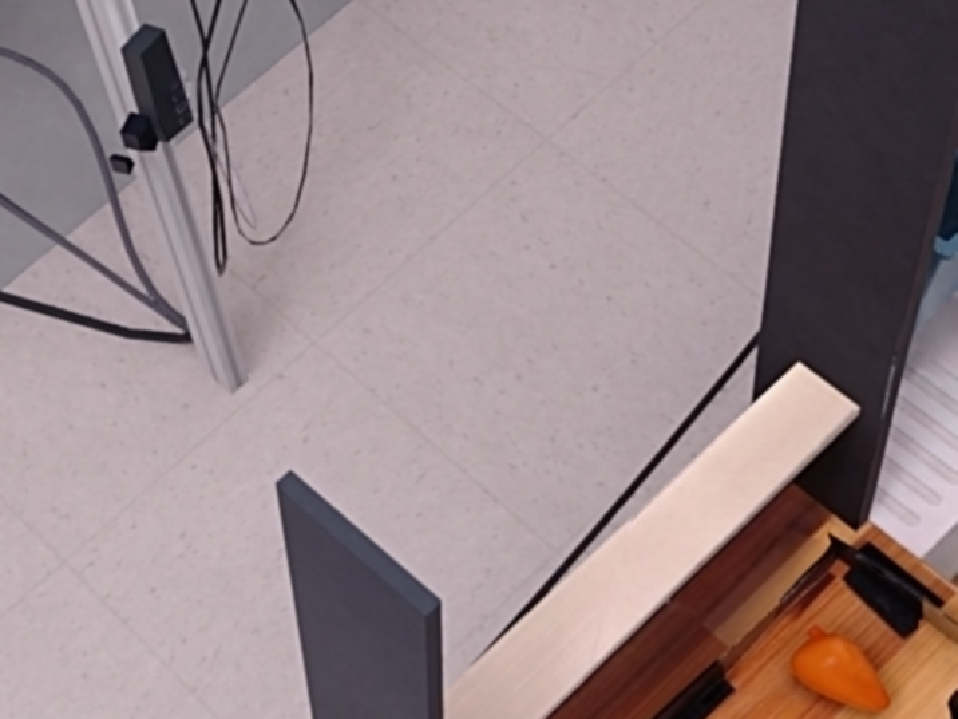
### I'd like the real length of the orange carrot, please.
2.0 in.

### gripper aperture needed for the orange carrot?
1.2 in.

